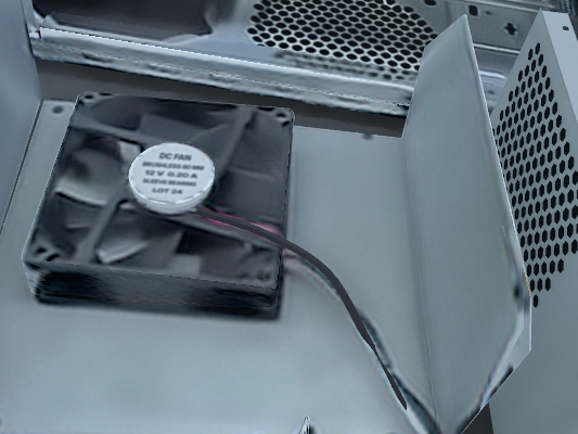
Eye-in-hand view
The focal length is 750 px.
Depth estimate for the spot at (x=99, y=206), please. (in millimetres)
247

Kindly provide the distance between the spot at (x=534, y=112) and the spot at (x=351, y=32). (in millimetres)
134

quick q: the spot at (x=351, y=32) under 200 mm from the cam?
Nope

